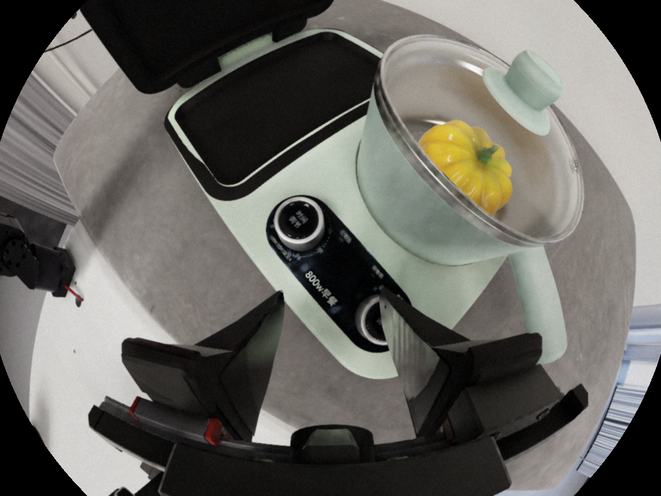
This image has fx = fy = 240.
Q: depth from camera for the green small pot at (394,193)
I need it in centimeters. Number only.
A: 12.7
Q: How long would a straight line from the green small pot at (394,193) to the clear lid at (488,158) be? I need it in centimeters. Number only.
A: 5.7
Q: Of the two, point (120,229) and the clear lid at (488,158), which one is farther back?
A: point (120,229)
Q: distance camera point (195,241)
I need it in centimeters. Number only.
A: 22.3
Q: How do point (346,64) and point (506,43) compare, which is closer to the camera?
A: point (346,64)
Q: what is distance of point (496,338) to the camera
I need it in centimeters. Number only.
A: 21.4
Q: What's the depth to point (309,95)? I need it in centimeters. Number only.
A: 21.1
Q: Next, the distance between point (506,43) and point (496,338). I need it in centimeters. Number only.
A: 60.4
